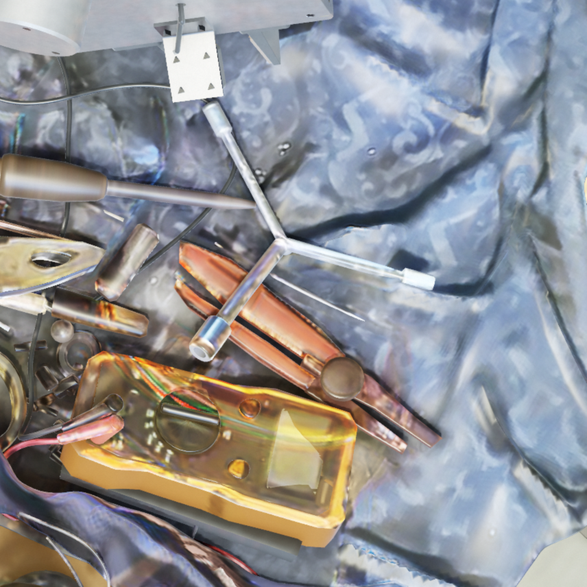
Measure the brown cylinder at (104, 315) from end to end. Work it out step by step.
Actual size ≈ 5.5 cm
Edge pixels: (53, 301), (148, 327)
Size in the image = sqrt((148 - 53)^2 + (327 - 301)^2) = 98 px
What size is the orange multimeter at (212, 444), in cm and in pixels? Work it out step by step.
Actual size ≈ 15.6 cm
Edge pixels: (74, 405), (349, 484)
Size in the image = sqrt((349 - 74)^2 + (484 - 405)^2) = 286 px
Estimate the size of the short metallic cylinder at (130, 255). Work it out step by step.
Actual size ≈ 4.7 cm
Edge pixels: (102, 296), (151, 228)
Size in the image = sqrt((151 - 102)^2 + (296 - 228)^2) = 84 px
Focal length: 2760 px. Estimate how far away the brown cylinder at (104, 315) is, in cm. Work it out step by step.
Depth = focal length * actual size / size in the image = 2760 * 5.5 / 98 = 154.9 cm
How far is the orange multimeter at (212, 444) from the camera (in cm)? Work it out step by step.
Depth = focal length * actual size / size in the image = 2760 * 15.6 / 286 = 150.5 cm
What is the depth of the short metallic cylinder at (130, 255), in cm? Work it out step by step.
Depth = focal length * actual size / size in the image = 2760 * 4.7 / 84 = 154.4 cm
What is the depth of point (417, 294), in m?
1.57
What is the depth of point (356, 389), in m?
1.53
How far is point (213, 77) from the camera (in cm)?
142.0
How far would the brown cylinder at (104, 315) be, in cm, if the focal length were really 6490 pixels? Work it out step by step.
Depth = focal length * actual size / size in the image = 6490 * 5.5 / 98 = 364.2 cm
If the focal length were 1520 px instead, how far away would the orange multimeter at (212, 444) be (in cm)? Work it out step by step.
Depth = focal length * actual size / size in the image = 1520 * 15.6 / 286 = 82.9 cm
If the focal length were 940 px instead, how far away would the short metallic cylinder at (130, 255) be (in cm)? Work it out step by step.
Depth = focal length * actual size / size in the image = 940 * 4.7 / 84 = 52.6 cm
